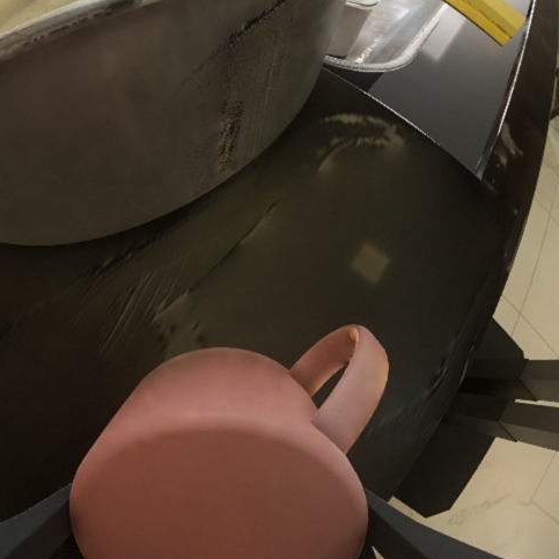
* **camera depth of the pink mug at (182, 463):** 6.4 cm
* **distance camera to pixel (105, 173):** 14.6 cm
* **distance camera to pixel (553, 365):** 51.5 cm
